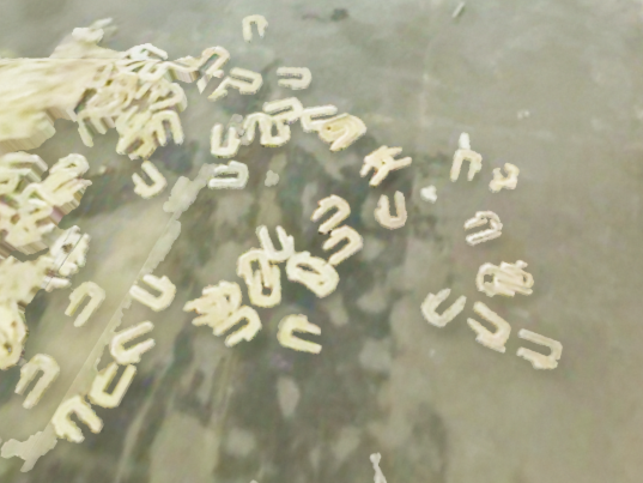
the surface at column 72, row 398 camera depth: 139 mm
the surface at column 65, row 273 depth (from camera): 155 mm
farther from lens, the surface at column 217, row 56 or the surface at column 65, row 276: the surface at column 217, row 56
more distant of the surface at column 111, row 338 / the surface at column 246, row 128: the surface at column 246, row 128
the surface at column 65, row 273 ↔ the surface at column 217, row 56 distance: 95 mm
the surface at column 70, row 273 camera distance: 155 mm
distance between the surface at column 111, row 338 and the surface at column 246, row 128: 81 mm
